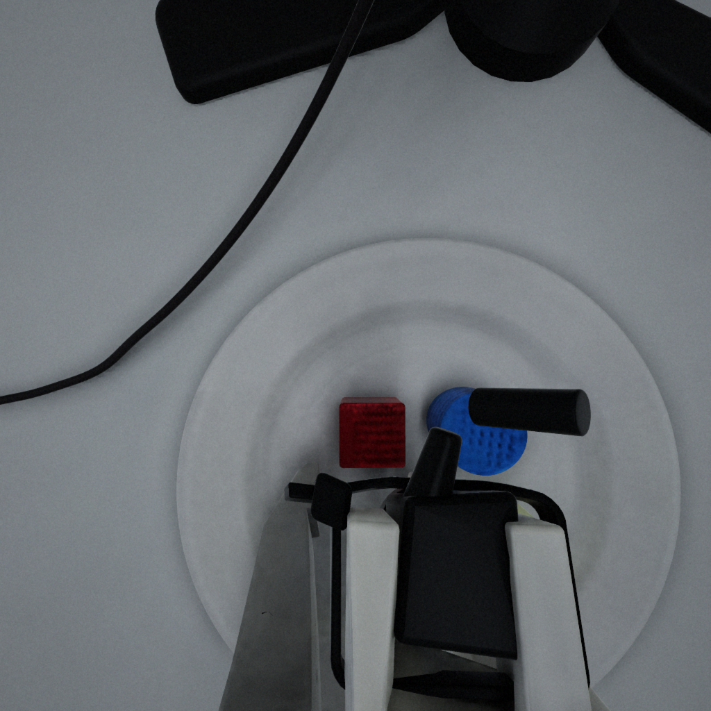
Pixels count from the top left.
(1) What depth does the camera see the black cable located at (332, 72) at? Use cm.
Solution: 8.4 cm
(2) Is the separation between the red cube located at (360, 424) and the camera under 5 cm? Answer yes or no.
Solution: No
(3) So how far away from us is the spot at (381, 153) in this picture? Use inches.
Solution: 5.1 in
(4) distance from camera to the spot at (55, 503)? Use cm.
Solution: 12.7 cm
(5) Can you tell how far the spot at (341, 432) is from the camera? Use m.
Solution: 0.105 m
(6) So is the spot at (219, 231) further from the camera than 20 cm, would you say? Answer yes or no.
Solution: No
